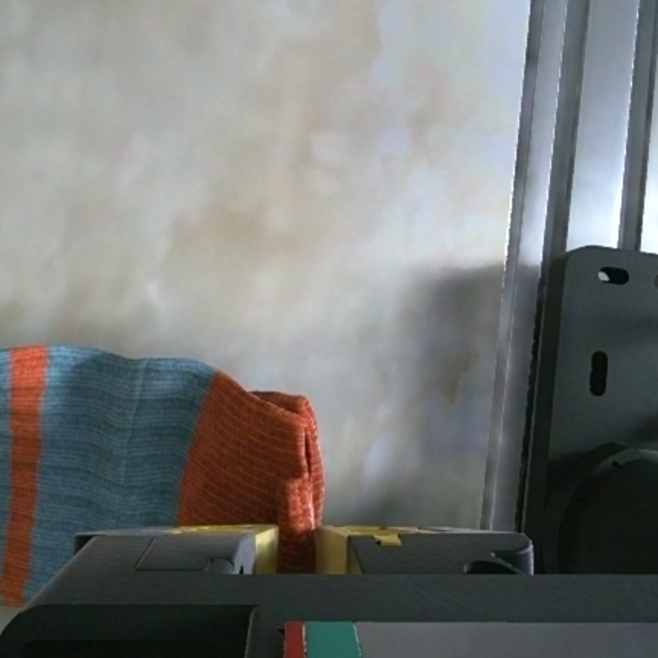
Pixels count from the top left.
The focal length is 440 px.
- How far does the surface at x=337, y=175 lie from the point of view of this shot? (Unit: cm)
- about 17.2 centimeters
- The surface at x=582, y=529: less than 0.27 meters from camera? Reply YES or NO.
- YES
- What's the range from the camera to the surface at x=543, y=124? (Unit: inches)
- about 7.2 inches
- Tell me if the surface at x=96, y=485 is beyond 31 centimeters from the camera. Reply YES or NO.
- NO
